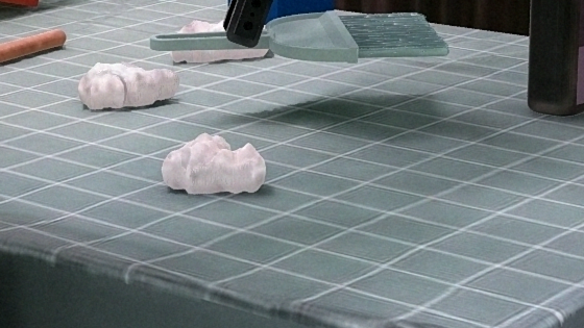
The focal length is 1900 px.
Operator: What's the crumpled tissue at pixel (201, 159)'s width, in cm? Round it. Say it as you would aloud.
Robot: Six centimetres
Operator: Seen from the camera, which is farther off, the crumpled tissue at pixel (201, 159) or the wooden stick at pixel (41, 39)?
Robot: The wooden stick
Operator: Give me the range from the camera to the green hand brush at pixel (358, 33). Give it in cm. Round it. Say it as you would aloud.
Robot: One hundred twenty-nine centimetres
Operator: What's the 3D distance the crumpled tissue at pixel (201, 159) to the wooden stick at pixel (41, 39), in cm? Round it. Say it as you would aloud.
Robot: Forty centimetres
